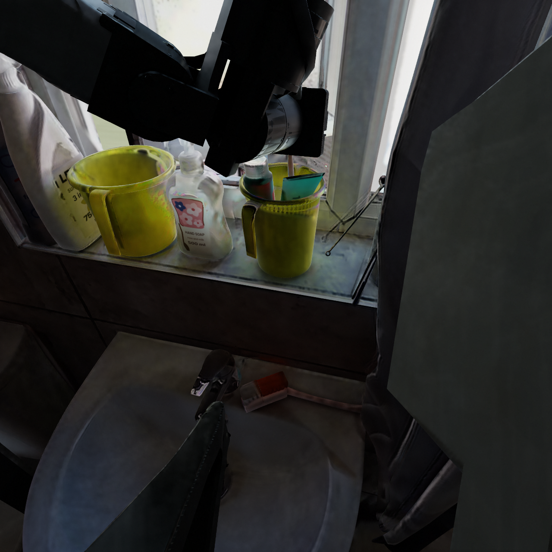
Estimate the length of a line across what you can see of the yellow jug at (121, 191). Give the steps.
True span ≈ 17.4 cm
Opposite edges: (121, 146), (122, 254)
Span in pixels = sqrt((122 - 121)^2 + (254 - 146)^2) = 108 px
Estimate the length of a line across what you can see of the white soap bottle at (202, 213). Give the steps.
True span ≈ 7.0 cm
Opposite edges: (175, 218), (223, 210)
Span in pixels = sqrt((223 - 175)^2 + (218 - 210)^2) = 49 px
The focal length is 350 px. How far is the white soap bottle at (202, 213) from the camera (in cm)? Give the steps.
Depth = focal length * true span / span in pixels = 350 * 7.0 / 49 = 50.0 cm
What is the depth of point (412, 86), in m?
0.260
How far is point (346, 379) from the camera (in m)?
0.595
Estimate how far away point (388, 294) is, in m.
0.360
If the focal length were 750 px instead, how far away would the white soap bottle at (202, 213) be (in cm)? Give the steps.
Depth = focal length * true span / span in pixels = 750 * 7.0 / 49 = 107.1 cm
